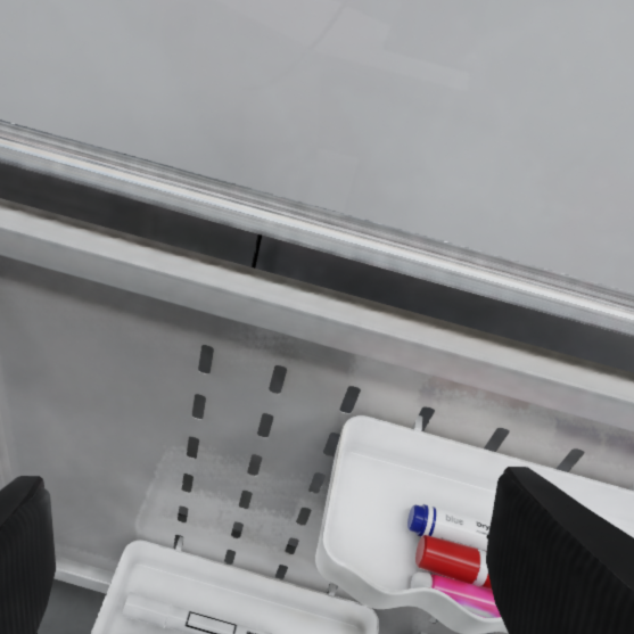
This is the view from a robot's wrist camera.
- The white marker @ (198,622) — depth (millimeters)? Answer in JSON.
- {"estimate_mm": 494}
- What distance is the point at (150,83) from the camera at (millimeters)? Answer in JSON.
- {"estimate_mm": 252}
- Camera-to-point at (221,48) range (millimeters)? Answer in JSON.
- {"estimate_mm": 239}
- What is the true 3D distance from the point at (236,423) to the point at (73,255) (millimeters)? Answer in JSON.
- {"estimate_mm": 141}
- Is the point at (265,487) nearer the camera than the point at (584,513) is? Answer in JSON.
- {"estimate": false}
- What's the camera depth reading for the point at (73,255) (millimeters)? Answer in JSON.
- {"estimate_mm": 313}
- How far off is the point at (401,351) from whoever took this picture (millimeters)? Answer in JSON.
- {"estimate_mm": 319}
